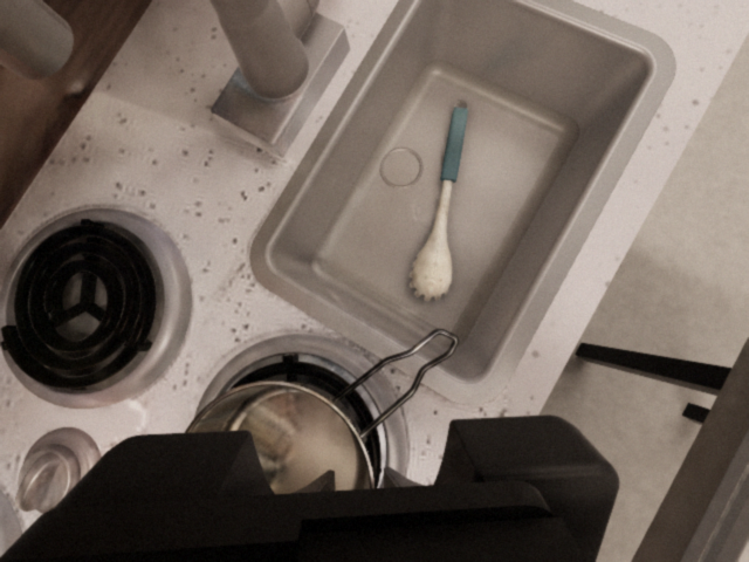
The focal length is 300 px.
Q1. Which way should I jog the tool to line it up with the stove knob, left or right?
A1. left

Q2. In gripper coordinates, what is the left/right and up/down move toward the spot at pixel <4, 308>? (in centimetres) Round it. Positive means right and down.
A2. (-24, -5)

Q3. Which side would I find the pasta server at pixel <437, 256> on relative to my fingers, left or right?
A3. right

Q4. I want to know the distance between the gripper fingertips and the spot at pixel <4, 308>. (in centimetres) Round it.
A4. 26

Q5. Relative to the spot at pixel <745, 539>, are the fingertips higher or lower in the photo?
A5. higher

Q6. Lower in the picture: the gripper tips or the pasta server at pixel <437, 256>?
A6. the gripper tips

